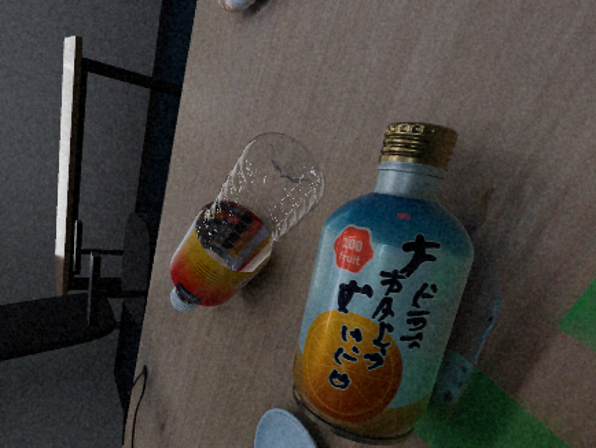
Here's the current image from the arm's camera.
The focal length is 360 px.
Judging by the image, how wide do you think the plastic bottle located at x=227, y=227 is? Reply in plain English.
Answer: The real-world width of the plastic bottle located at x=227, y=227 is close to 5.3 centimetres.
